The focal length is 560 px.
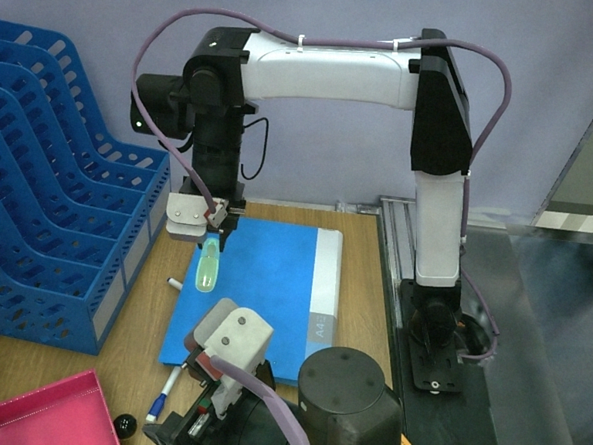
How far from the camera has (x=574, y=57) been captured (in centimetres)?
87.2

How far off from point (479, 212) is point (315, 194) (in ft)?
1.080

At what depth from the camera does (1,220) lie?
69.7 centimetres

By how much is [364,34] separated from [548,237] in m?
0.535

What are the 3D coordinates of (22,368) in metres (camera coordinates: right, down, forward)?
(-0.369, 0.197, 0.755)

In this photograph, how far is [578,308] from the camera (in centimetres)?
95.1

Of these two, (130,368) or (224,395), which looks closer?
(224,395)

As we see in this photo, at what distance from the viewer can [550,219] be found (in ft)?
7.499

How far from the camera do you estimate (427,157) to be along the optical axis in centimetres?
58.8

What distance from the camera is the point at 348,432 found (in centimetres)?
33.3

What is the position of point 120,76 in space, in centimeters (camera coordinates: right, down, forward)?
(-28.9, -23.8, 91.7)

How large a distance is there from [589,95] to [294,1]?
50.7 centimetres

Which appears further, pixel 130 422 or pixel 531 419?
pixel 531 419

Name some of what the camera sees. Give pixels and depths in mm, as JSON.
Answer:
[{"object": "green highlighter", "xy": [201, 280], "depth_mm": 715}, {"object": "blue file rack", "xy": [28, 215], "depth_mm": 760}]

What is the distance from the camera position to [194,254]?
3.010 feet

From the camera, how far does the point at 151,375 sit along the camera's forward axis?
77.1cm

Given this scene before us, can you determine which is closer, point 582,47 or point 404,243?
point 582,47

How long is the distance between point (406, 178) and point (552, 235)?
303mm
